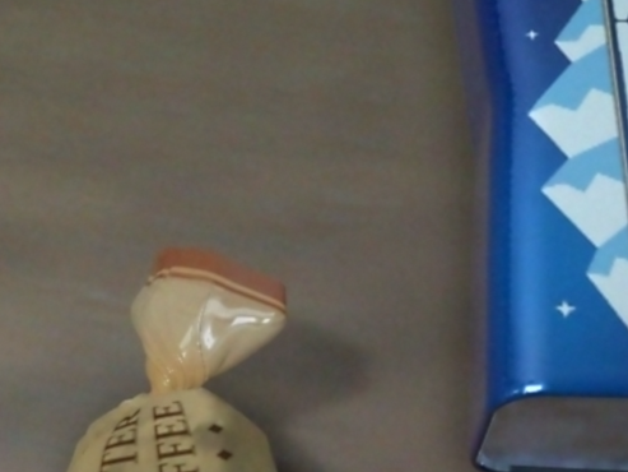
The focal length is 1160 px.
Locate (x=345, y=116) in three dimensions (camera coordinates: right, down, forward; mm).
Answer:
(4, -16, 153)

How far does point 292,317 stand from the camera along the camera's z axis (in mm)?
137

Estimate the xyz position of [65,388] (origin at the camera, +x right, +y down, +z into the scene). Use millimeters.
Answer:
(-28, 17, 132)

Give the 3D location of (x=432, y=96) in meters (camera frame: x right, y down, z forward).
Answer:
(0.016, -0.019, 0.156)

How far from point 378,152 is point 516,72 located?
0.087 feet

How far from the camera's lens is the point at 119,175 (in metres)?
0.148

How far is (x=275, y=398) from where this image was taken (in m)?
0.132

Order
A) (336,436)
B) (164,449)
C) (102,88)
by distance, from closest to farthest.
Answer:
(164,449), (336,436), (102,88)

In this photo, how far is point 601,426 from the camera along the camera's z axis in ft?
0.384

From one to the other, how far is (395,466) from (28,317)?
0.152ft

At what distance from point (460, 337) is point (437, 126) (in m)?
0.031

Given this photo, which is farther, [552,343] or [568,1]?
[568,1]

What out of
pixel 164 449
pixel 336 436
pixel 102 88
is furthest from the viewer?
pixel 102 88

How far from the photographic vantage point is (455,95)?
156 mm

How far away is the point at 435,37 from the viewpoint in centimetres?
16.1

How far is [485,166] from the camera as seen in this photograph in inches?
5.12

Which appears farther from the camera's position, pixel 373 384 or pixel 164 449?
pixel 373 384

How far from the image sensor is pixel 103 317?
137 mm

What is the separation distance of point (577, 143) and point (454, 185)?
1.07 inches

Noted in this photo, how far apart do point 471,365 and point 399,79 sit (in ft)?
0.154

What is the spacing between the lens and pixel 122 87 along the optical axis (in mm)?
155

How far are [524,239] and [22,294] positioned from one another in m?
0.060
